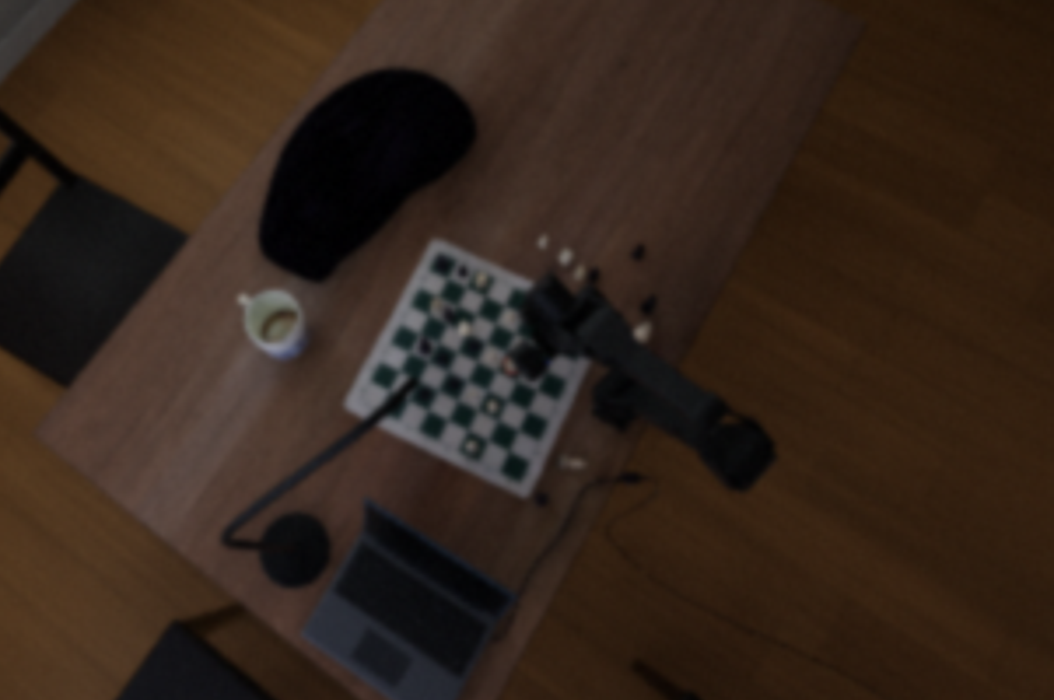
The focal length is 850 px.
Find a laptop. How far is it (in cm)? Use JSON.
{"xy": [435, 638], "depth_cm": 135.2}
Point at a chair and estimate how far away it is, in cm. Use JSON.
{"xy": [75, 299], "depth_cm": 193.1}
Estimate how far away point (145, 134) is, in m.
2.60
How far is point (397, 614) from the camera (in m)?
1.37
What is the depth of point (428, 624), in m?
1.36
